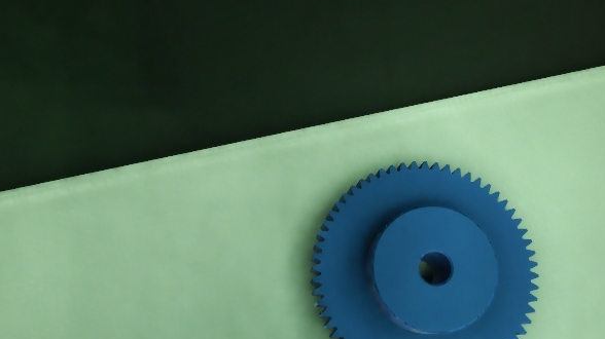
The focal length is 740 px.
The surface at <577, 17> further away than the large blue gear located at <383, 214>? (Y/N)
Y
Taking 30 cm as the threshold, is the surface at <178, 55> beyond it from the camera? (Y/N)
N
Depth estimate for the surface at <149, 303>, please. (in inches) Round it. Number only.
8
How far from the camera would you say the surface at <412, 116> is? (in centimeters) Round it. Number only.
22
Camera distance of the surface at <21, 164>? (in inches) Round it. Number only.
9
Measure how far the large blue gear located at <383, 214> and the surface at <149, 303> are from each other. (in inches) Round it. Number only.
3
